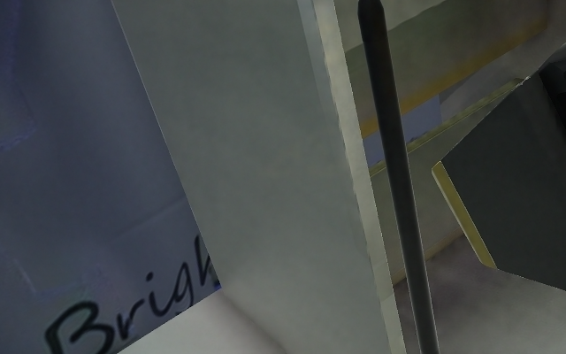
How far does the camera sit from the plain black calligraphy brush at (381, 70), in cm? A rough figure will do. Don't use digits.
twenty-two centimetres
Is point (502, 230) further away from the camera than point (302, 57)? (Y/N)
N
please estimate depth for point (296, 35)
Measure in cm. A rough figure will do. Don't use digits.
twenty-six centimetres
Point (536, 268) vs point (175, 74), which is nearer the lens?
point (536, 268)
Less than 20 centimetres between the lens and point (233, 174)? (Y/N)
N
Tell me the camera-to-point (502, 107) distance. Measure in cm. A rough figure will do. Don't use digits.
fourteen centimetres
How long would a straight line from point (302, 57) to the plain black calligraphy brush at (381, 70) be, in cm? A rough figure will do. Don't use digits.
five centimetres
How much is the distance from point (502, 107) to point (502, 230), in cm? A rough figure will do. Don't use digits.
four centimetres
